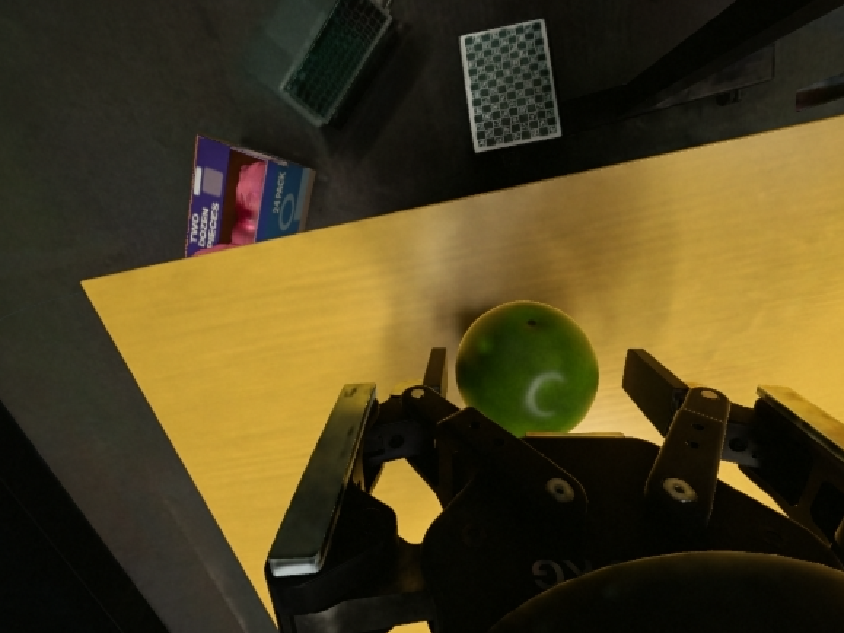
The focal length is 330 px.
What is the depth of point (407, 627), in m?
0.269
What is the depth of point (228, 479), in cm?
22.3
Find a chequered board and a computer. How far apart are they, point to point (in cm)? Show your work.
Chequered board: pixel (522, 115), depth: about 72.0 cm
Computer: pixel (340, 67), depth: about 71.6 cm
Offset in the image plane: about 41.1 cm
Depth offset = 72.0 - 71.6 = 0.4 cm
Distance = sqrt(offset in the image plane^2 + depth offset^2) = sqrt(41.1^2 + 0.4^2) = 41.1 cm
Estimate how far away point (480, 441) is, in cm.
8.5
